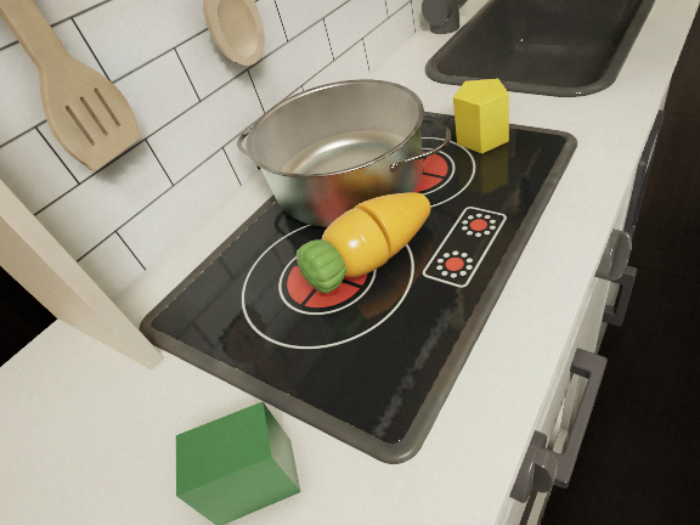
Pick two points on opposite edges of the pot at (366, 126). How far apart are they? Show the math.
Physical size ≈ 10.9 cm
Edges: (266, 178), (423, 115)
Apparent size = √((423 − 266)² + (178 − 115)²) = 169 px
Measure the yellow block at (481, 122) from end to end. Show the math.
Physical size ≈ 5.3 cm
Edges: (481, 80), (481, 152)
Apparent size = 152 − 80 = 72 px
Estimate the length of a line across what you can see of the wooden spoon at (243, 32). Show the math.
Physical size ≈ 3.6 cm
Edges: (210, 32), (263, 32)
Apparent size = 263 − 210 = 53 px
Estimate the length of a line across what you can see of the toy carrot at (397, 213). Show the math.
Physical size ≈ 3.0 cm
Edges: (385, 195), (414, 236)
Apparent size = √((414 − 385)² + (236 − 195)²) = 50 px
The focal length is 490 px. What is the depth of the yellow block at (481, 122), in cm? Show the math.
Depth = focal length × physical size ÷ apparent size = 490 × 5.3 ÷ 72 = 36.1 cm
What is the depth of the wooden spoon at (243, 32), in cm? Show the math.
Depth = focal length × physical size ÷ apparent size = 490 × 3.6 ÷ 53 = 33.3 cm
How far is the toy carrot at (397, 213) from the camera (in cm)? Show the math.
Depth = focal length × physical size ÷ apparent size = 490 × 3.0 ÷ 50 = 29.4 cm
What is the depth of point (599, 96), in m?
0.406
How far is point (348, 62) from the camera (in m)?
0.467
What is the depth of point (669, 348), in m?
0.849
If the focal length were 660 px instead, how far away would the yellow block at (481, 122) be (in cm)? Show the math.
Depth = focal length × physical size ÷ apparent size = 660 × 5.3 ÷ 72 = 48.6 cm
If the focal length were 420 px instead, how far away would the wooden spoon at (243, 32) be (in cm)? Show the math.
Depth = focal length × physical size ÷ apparent size = 420 × 3.6 ÷ 53 = 28.5 cm
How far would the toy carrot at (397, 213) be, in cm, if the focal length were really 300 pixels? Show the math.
Depth = focal length × physical size ÷ apparent size = 300 × 3.0 ÷ 50 = 18.0 cm
